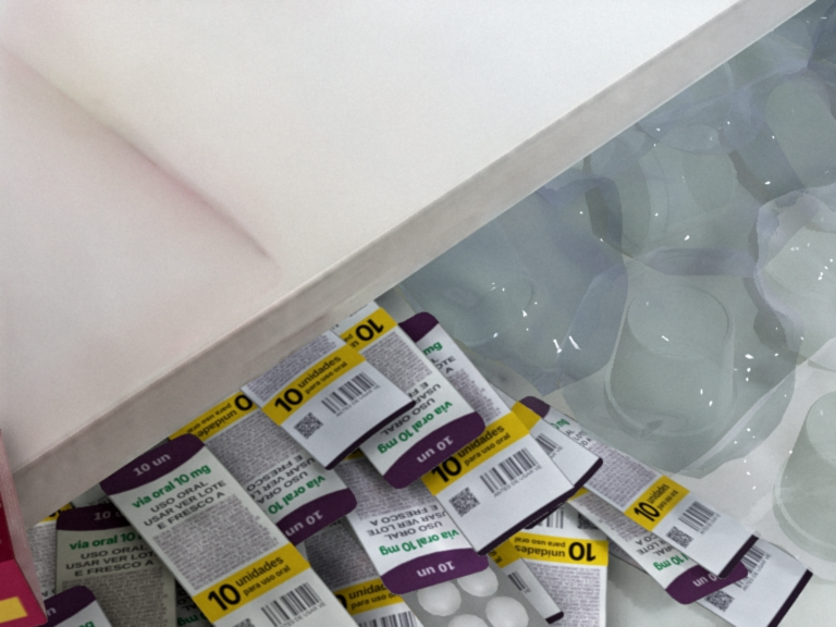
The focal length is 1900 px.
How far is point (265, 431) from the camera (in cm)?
68.8
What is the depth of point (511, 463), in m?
0.67
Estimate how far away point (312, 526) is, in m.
0.66
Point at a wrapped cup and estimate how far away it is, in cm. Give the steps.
Position in the image: (684, 209)
Endpoints: (600, 175), (797, 197)
Size in pixels = sqrt((797 - 600)^2 + (197 - 175)^2) = 198 px
True size: about 7.7 cm
Distance = focal length * true size / size in pixels = 1900 * 7.7 / 198 = 73.9 cm
